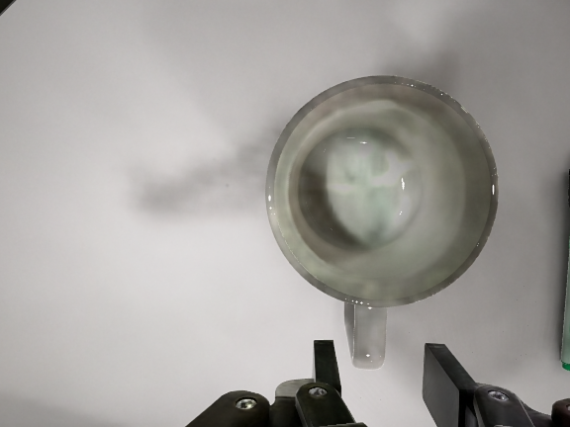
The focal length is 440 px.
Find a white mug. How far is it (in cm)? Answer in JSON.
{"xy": [346, 161], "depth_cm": 25.6}
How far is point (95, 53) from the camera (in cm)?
25.8
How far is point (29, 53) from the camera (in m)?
0.26
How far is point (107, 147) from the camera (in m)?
0.26
